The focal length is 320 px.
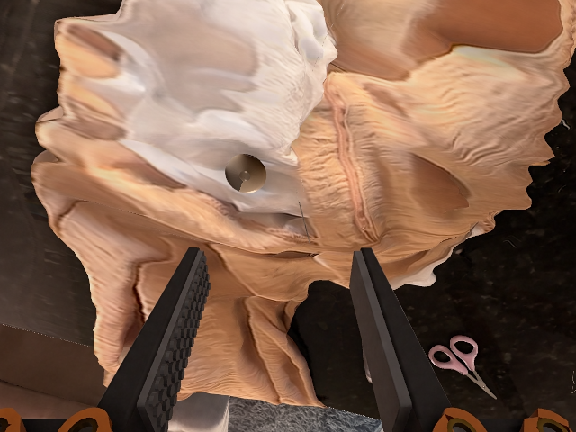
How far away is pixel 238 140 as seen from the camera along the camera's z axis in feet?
0.540

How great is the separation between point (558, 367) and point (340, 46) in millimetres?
333

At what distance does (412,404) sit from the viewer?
77 millimetres

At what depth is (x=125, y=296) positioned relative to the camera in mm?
260

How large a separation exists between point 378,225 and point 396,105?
7.2cm

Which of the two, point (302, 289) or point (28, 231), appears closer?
point (302, 289)

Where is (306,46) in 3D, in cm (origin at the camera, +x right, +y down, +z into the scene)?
(0.9, -8.6, 16.1)

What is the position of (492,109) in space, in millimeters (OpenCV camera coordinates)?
(100, -52, 155)

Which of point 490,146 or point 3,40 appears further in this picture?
point 3,40

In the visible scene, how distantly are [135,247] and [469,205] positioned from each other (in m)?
0.235

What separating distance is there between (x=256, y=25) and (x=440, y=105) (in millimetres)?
99

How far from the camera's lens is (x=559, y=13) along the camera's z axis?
0.461ft

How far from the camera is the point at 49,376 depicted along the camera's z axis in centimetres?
126.4

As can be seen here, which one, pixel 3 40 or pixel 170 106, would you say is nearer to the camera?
pixel 170 106

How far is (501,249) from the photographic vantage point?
24.6 centimetres

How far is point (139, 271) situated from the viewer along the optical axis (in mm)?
257

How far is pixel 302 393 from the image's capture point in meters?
0.342

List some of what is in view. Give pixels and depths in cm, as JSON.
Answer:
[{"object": "round button", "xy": [243, 168], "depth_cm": 16.8}, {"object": "pink scissors", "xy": [470, 362], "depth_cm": 29.0}]
